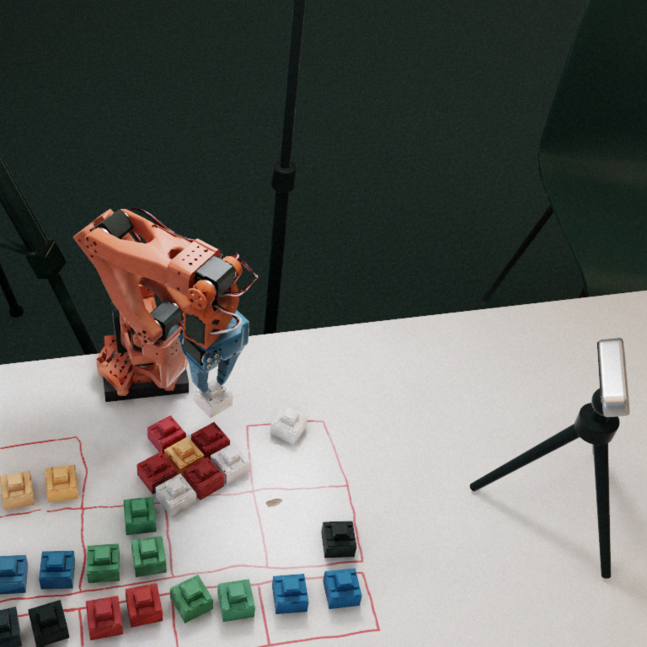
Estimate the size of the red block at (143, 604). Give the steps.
True span ≈ 3.7 cm
Opposite edges: (140, 586), (147, 624)
Span in pixels = sqrt((147 - 140)^2 + (624 - 586)^2) = 39 px
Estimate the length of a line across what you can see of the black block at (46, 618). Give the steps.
True span ≈ 3.7 cm
Opposite edges: (43, 604), (53, 642)
Span in pixels = sqrt((53 - 43)^2 + (642 - 604)^2) = 39 px
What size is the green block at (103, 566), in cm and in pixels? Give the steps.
True span ≈ 3.7 cm
Opposite edges: (103, 544), (103, 582)
Span in pixels = 582 - 544 = 38 px
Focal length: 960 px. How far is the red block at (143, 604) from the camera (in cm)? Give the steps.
Distance = focal length * true span / span in pixels = 960 * 3.7 / 39 = 91.1 cm
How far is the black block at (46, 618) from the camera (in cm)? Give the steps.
Distance = focal length * true span / span in pixels = 960 * 3.7 / 39 = 91.1 cm
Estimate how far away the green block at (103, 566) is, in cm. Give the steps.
Distance = focal length * true span / span in pixels = 960 * 3.7 / 38 = 93.5 cm
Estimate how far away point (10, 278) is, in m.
2.361
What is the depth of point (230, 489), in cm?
106.3
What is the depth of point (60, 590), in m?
0.967
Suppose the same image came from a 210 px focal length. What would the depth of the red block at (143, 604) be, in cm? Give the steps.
Distance = focal length * true span / span in pixels = 210 * 3.7 / 39 = 19.9 cm
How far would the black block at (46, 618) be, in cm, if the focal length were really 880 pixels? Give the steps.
Distance = focal length * true span / span in pixels = 880 * 3.7 / 39 = 83.5 cm
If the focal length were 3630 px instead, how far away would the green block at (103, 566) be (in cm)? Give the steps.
Distance = focal length * true span / span in pixels = 3630 * 3.7 / 38 = 353.4 cm
